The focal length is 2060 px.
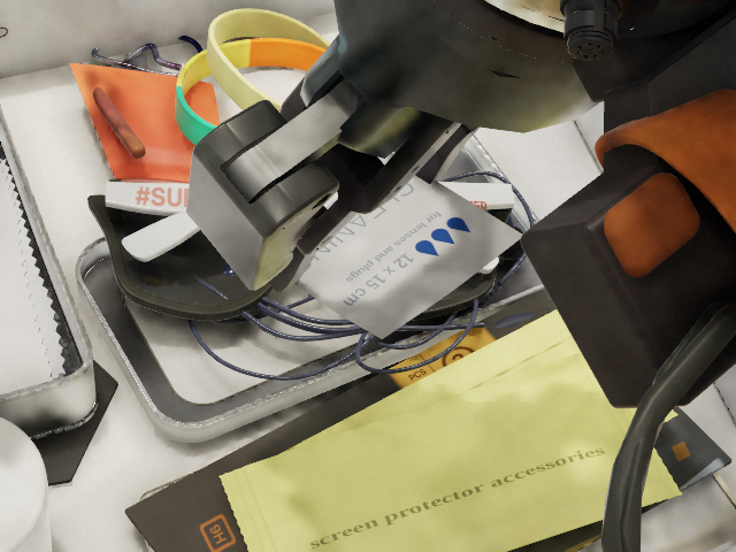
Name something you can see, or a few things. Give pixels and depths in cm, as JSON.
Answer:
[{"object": "earphones", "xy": [346, 331], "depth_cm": 67.2}, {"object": "yellow sachet", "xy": [527, 351], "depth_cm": 66.7}]

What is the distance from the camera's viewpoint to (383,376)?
0.667m

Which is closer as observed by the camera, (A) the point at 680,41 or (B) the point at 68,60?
(A) the point at 680,41

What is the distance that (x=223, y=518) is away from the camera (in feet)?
2.066

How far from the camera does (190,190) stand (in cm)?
48.8

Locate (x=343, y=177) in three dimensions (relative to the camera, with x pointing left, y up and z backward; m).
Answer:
(0.006, 0.024, -0.501)

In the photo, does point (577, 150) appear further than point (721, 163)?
Yes

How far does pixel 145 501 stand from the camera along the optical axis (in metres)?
0.634

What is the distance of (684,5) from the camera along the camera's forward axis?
0.393m

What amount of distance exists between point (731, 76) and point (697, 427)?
0.268m

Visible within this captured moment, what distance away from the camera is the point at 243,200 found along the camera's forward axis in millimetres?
456

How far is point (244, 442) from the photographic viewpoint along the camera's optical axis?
2.171 ft

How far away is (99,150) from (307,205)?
292mm

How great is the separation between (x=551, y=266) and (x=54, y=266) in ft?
0.998

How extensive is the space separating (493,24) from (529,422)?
0.254 metres

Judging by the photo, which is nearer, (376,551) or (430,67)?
(430,67)

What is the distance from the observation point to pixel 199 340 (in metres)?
0.670

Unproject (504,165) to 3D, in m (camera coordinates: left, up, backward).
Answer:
(-0.049, 0.040, -0.742)
